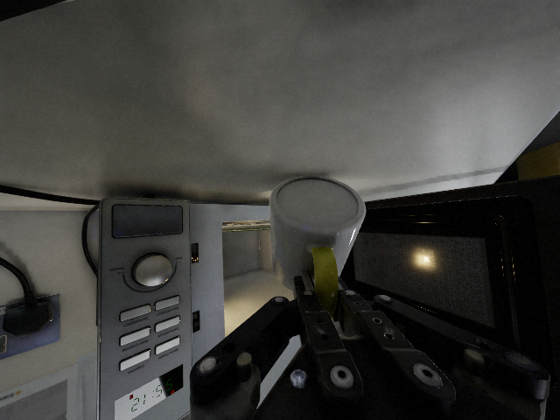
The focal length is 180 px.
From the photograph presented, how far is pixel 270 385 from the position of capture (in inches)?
19.46

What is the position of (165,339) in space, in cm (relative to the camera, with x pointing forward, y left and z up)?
(18.8, 12.0, -13.6)

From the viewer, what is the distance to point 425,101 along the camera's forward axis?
73 mm

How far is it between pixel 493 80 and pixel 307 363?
0.122m

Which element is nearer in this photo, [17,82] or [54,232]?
[17,82]

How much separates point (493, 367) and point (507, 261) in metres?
0.218

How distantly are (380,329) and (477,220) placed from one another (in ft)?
0.844

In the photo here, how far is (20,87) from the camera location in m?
0.056

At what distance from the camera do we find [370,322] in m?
0.079

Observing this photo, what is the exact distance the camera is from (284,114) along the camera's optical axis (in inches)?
3.04

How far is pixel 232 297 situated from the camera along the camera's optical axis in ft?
1.352

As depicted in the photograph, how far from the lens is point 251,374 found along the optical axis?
6.8 centimetres

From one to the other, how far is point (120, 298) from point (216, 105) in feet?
0.657

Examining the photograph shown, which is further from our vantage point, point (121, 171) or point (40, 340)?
point (40, 340)

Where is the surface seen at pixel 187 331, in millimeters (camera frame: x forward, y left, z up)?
(203, 105, -138)

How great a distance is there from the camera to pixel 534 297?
179 millimetres

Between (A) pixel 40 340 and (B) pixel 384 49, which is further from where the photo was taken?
(A) pixel 40 340

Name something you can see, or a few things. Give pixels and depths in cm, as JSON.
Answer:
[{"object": "black power cord", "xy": [48, 196], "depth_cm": 18.8}, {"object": "white cup", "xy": [312, 221], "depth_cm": 13.5}, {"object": "socket", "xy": [44, 335], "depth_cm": 32.1}, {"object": "black plug", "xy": [22, 317], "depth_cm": 29.3}]
